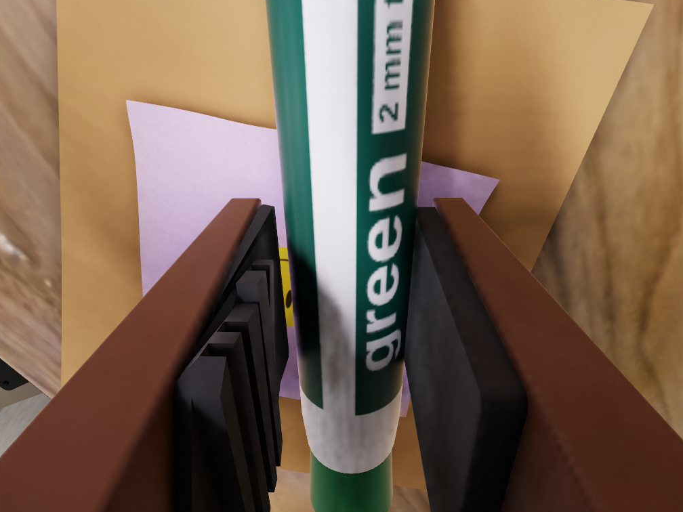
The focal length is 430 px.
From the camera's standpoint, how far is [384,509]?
87 mm

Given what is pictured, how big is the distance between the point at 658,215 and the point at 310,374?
0.102m

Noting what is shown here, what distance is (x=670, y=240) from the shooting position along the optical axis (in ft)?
0.376

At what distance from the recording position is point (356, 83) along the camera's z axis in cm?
4.2

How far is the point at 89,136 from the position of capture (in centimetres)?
9.4

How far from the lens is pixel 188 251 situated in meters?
0.046

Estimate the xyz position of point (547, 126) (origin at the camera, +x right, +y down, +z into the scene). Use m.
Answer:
(0.044, -0.028, 0.092)

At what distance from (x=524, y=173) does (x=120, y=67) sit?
8.9cm

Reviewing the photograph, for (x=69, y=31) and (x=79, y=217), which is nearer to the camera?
(x=69, y=31)

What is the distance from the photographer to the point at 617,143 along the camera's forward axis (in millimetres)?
101

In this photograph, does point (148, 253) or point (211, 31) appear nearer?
point (211, 31)

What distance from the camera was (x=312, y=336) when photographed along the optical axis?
0.201ft

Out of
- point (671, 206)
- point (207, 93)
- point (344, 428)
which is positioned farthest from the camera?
point (671, 206)

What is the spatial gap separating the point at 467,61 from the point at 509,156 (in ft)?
0.074

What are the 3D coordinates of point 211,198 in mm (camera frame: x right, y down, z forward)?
(-29, -13, 97)

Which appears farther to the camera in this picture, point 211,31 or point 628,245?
point 628,245

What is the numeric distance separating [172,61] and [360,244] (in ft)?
0.206

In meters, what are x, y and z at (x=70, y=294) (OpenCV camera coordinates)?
(-0.072, 0.010, 0.114)

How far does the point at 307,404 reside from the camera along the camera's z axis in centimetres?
7.1

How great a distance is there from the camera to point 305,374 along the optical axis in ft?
0.221

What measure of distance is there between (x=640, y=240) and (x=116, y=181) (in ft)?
0.437

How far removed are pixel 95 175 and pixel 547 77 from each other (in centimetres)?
10.0

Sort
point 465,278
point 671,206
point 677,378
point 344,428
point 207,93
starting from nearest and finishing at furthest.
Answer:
point 465,278
point 344,428
point 207,93
point 671,206
point 677,378
